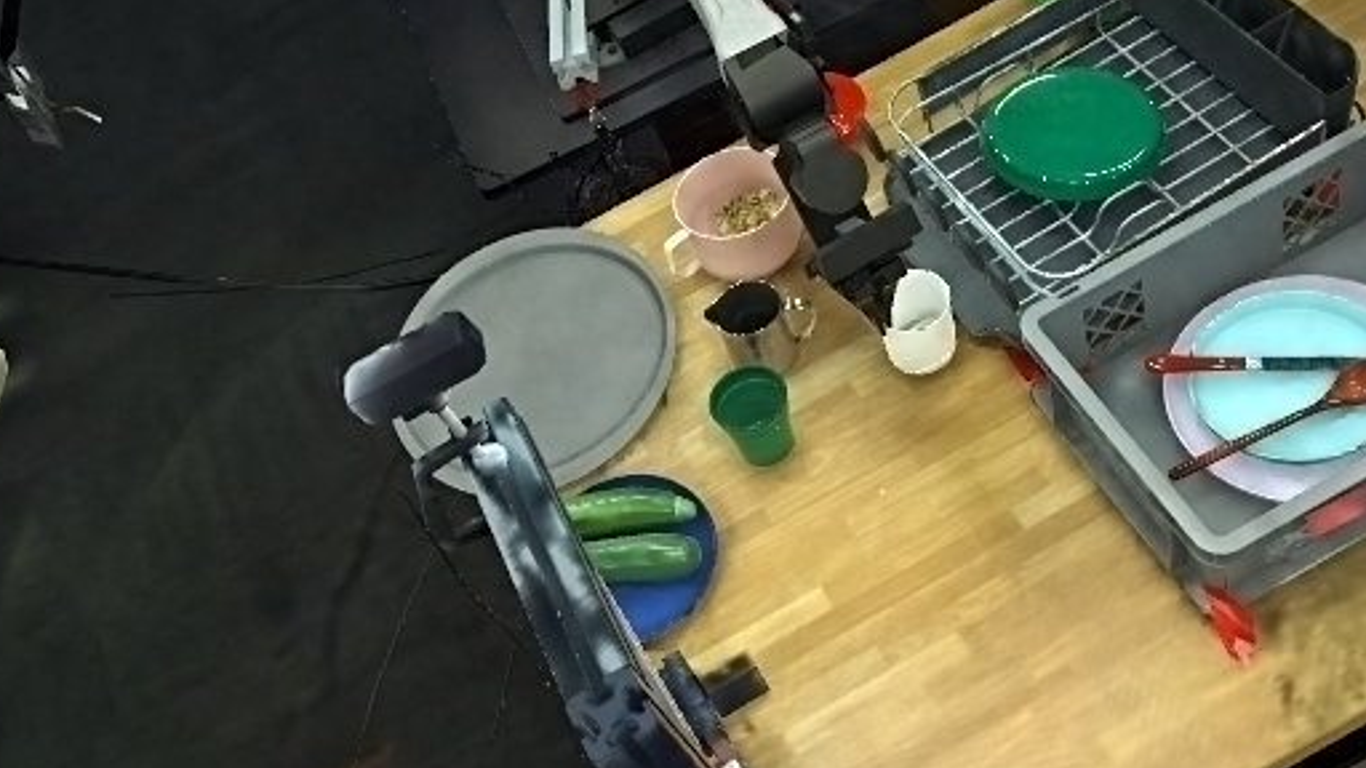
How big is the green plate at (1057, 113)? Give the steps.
Actual size ~ 18.3 cm
Edge pixels: (979, 134), (1168, 134)
Size in pixels = 1168 - 979 = 189 px
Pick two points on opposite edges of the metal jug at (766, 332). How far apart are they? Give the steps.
Actual size ~ 10.3 cm
Edge pixels: (707, 308), (800, 347)
Size in pixels = sqrt((800 - 707)**2 + (347 - 308)**2) = 101 px
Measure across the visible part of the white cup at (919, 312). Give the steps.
Actual size ~ 10.0 cm
Edge pixels: (919, 269), (919, 373)
Size in pixels = 373 - 269 = 104 px
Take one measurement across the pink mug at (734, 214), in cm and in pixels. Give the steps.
Actual size ~ 14.6 cm
Edge pixels: (728, 279), (741, 146)
Size in pixels = sqrt((741 - 728)**2 + (279 - 146)**2) = 134 px
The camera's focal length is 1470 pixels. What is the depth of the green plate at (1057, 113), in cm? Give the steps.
Depth = focal length * actual size / size in pixels = 1470 * 18.3 / 189 = 142.3 cm
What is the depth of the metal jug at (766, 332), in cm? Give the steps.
Depth = focal length * actual size / size in pixels = 1470 * 10.3 / 101 = 149.9 cm
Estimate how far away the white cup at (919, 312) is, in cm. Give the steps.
Depth = focal length * actual size / size in pixels = 1470 * 10.0 / 104 = 141.3 cm
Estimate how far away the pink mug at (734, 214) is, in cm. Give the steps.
Depth = focal length * actual size / size in pixels = 1470 * 14.6 / 134 = 160.2 cm
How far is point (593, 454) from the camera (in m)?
1.49
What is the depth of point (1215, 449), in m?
1.28
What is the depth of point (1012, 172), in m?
1.44
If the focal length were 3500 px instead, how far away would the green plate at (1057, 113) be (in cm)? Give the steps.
Depth = focal length * actual size / size in pixels = 3500 * 18.3 / 189 = 338.9 cm
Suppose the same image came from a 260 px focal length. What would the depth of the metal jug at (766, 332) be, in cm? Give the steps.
Depth = focal length * actual size / size in pixels = 260 * 10.3 / 101 = 26.5 cm
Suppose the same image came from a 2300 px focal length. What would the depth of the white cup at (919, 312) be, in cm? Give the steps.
Depth = focal length * actual size / size in pixels = 2300 * 10.0 / 104 = 221.2 cm
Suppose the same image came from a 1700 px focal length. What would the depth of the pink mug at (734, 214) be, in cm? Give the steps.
Depth = focal length * actual size / size in pixels = 1700 * 14.6 / 134 = 185.2 cm
